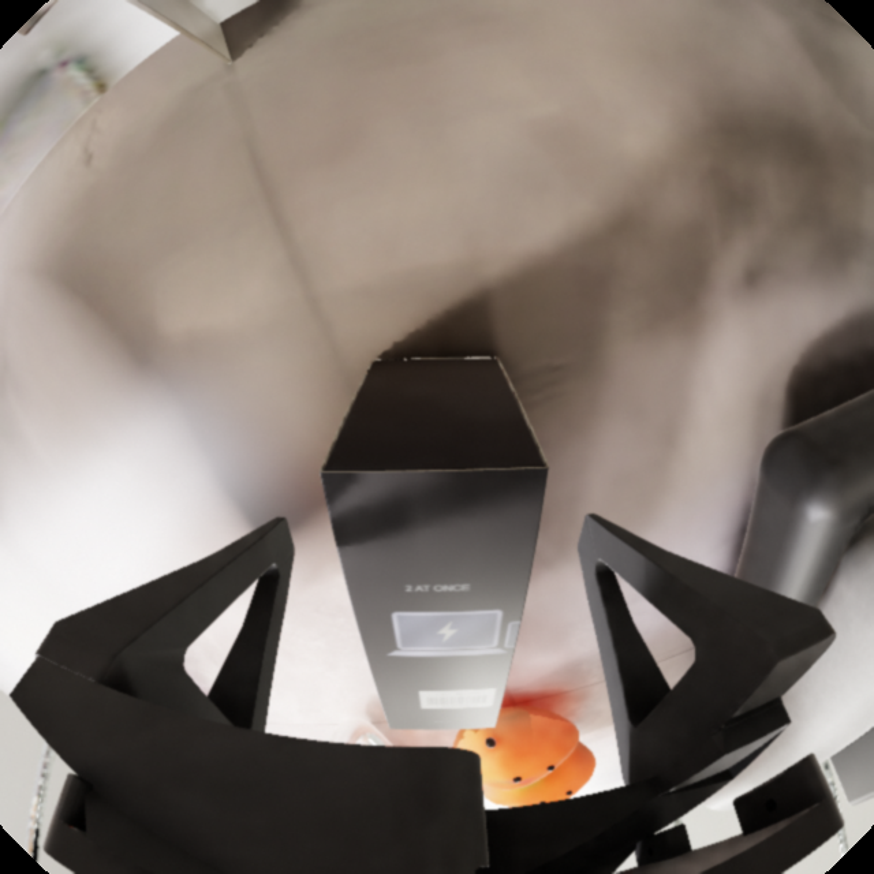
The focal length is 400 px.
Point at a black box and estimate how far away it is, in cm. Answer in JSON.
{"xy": [463, 469], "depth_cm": 10.2}
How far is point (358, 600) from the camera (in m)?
0.126
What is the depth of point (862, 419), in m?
0.126
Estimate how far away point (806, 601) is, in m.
0.140
